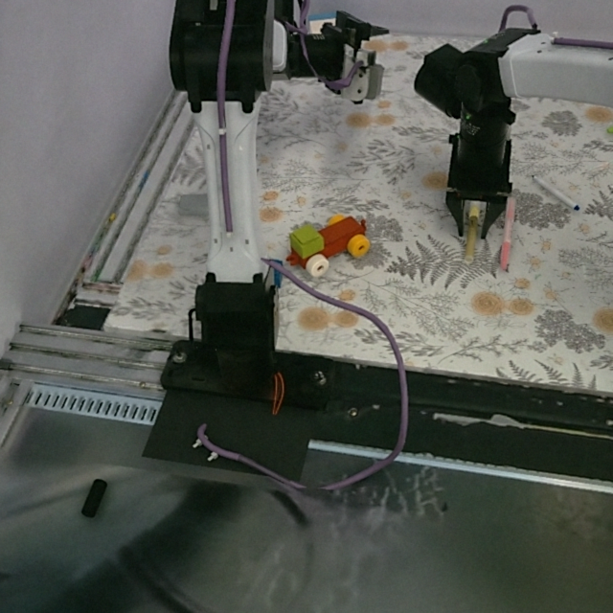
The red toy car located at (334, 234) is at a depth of 121 cm.
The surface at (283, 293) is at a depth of 119 cm.
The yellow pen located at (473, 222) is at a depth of 124 cm.
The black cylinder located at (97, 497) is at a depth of 98 cm.
